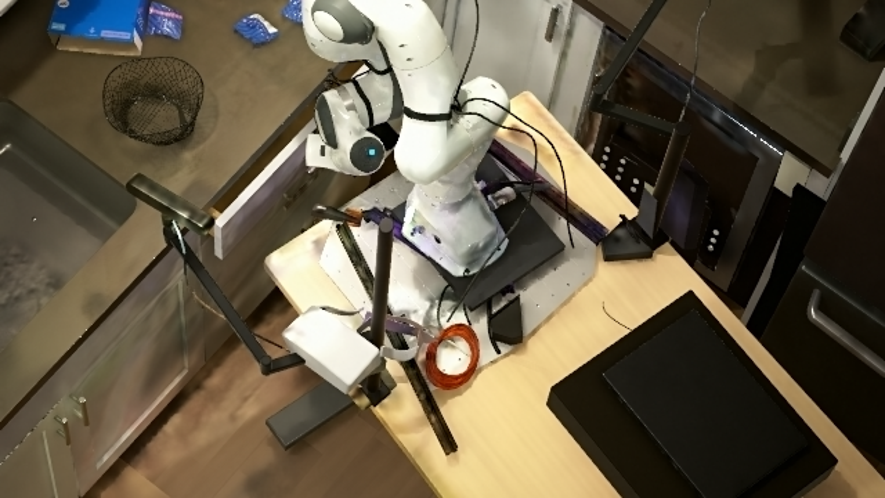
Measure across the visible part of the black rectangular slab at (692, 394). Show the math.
Physical size ~ 34.0 cm
Edges: (648, 341), (761, 478)
Size in pixels = sqrt((761 - 648)**2 + (478 - 341)**2) = 178 px
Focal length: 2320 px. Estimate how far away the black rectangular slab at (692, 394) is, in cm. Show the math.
Depth = focal length * physical size / size in pixels = 2320 * 34.0 / 178 = 443.1 cm
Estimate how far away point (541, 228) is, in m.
4.62
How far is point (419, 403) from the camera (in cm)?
449.8
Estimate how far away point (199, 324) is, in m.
5.10
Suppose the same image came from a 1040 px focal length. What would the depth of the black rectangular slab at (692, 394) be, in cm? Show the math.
Depth = focal length * physical size / size in pixels = 1040 * 34.0 / 178 = 198.7 cm
